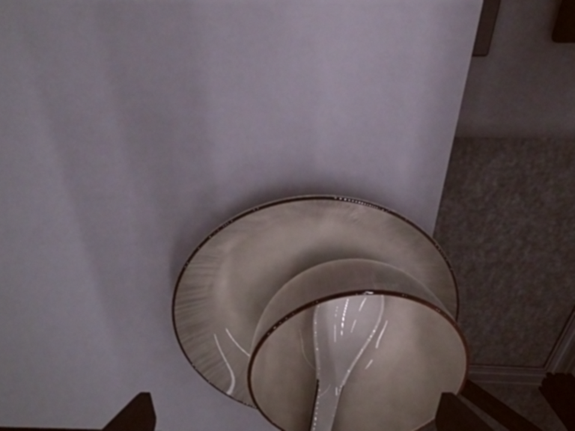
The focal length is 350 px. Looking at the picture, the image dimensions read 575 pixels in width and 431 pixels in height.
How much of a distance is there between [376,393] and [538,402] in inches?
53.92

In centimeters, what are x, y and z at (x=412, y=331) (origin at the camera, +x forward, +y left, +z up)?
(22.1, -7.9, -7.4)

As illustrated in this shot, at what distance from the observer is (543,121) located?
60.2 centimetres

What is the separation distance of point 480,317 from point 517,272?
6.90 inches

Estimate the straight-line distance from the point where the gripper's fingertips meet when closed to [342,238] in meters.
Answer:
0.12

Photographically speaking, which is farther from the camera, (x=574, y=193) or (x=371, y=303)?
(x=574, y=193)

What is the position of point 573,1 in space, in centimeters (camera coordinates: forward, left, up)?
(49.8, -41.1, 30.7)

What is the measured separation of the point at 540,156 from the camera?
820mm

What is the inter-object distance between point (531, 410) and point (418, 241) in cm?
144.3

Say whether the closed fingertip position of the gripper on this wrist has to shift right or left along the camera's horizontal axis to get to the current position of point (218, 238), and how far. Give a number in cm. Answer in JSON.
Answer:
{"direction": "left", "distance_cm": 4.1}

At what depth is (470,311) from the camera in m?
1.03

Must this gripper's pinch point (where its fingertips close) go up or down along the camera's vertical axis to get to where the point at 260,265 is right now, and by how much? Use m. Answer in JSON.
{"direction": "up", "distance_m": 0.027}

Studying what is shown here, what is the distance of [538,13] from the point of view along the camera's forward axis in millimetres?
531

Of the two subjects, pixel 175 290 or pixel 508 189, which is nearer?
pixel 175 290

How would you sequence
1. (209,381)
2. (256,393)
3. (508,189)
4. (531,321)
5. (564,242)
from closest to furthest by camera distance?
(256,393) → (209,381) → (508,189) → (564,242) → (531,321)

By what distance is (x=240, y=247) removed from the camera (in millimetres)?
216

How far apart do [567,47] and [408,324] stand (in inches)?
23.51

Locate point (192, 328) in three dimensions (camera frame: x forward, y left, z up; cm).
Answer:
(23.1, 6.3, -7.6)

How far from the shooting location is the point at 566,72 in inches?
22.32

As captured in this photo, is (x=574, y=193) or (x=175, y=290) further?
(x=574, y=193)

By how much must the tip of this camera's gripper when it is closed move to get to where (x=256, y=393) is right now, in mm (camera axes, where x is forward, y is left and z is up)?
(80, 20, -38)

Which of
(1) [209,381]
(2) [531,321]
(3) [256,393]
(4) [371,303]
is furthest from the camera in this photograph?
(2) [531,321]

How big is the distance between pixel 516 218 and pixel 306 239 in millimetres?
890

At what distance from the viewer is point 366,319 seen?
0.22 meters

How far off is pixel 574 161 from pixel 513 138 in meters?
0.17

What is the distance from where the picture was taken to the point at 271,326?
0.545ft

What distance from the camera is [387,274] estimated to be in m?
0.17
